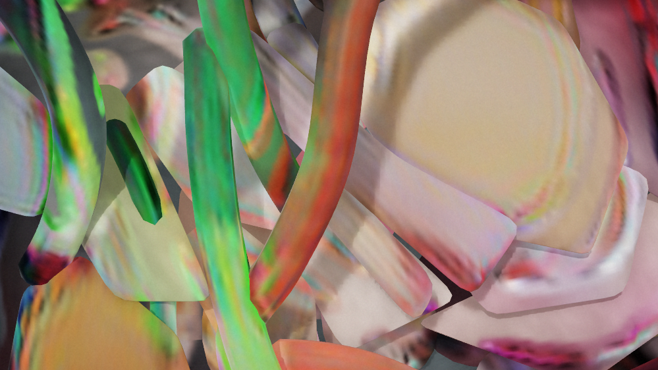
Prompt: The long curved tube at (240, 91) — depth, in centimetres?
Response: The long curved tube at (240, 91) sits 15.0cm from the camera.

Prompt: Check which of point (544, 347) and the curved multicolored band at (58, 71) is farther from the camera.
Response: Given point (544, 347) and the curved multicolored band at (58, 71), the farther one from the lens is point (544, 347).

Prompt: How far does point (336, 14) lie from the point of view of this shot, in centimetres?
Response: From the lens, point (336, 14) is about 13.2cm away.

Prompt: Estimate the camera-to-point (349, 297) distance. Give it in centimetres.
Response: Looking through the camera, point (349, 297) is about 17.0cm away.

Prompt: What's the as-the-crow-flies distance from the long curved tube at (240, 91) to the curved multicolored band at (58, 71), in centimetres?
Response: The estimated distance from the curved multicolored band at (58, 71) to the long curved tube at (240, 91) is 3.2cm.

